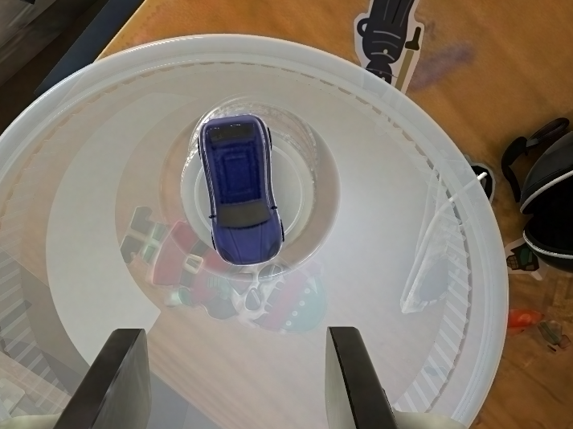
(1) The black oval case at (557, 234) sideways from the fingers: how far?
Solution: right 221mm
(2) Gripper needs to go left or right to reach pixel (530, 222)?
Solution: right
(3) Measure the sideways offset of pixel (472, 129) from the jaws.
Solution: right 154mm
(4) Is 180mm more than the distance from the fingertips to the small blue toy car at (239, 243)?
Solution: yes
(5) How much does the wrist need to advance for the fingertips to be even with the black oval case?
Solution: 245mm
(6) Does the end effector need a leftward or rightward shift to align with pixel (496, 152)?
Solution: right
(7) By how much should the gripper move forward to bring its tips level with pixel (530, 222)?
Solution: 242mm
